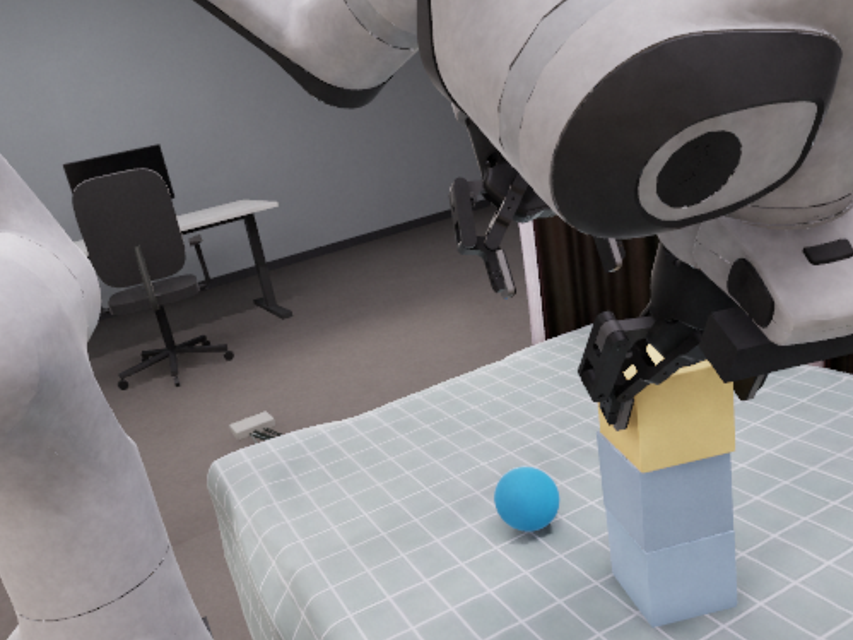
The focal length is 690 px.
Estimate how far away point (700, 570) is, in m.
0.530
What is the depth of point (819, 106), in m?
0.252
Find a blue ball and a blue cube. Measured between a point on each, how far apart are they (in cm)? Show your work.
Blue ball: pixel (520, 505), depth: about 65.7 cm
Blue cube: pixel (679, 587), depth: about 53.3 cm
Offset across the image: about 10.0 cm
Depth offset = 65.7 - 53.3 = 12.4 cm
Straight-line distance = sqrt(offset across the image^2 + depth offset^2) = sqrt(10.0^2 + 12.4^2) = 15.9 cm
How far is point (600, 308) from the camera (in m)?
1.229
